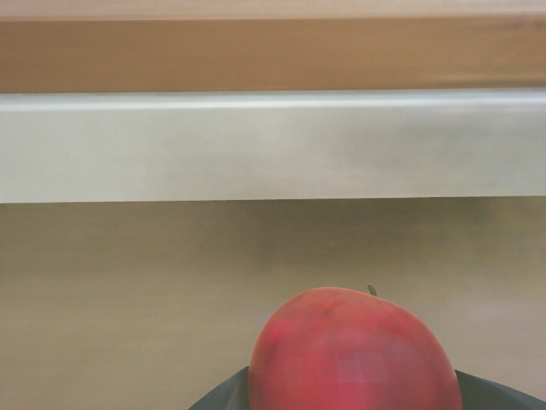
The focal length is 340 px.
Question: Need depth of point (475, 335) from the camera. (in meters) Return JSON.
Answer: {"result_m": 0.244}

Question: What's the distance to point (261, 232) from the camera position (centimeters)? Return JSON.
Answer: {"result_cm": 29.7}

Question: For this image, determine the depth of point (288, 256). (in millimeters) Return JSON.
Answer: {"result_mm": 283}

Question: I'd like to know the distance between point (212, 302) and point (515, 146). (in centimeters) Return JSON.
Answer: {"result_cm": 21.5}

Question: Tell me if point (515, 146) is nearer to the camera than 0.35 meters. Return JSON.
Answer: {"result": true}

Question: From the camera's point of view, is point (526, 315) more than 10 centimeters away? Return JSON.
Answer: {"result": true}

